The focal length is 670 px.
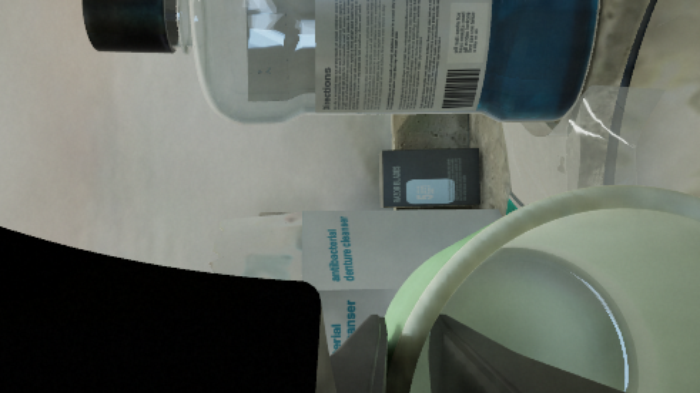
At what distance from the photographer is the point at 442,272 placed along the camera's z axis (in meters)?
0.102

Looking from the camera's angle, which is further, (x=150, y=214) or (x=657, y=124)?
(x=150, y=214)

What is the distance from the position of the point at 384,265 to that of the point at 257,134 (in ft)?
0.751

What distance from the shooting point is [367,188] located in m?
0.639

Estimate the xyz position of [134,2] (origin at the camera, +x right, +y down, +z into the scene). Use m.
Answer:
(-0.111, -0.100, 0.347)

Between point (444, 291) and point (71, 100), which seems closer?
point (444, 291)

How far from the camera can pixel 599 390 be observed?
0.206ft

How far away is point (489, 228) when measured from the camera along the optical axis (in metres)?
0.103

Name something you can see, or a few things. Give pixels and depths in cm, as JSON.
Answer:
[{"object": "small blade box", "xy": [424, 182], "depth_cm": 58.8}]

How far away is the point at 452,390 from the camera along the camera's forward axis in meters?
0.093

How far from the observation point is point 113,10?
348 mm

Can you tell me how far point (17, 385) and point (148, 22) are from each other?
351mm

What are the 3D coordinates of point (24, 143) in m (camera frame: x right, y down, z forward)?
(-0.296, -0.049, 0.622)

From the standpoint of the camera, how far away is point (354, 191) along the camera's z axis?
0.639m

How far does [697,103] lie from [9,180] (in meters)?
0.563

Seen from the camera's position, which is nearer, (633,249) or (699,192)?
(633,249)

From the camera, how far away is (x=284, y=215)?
0.521 meters

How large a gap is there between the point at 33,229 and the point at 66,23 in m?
0.192
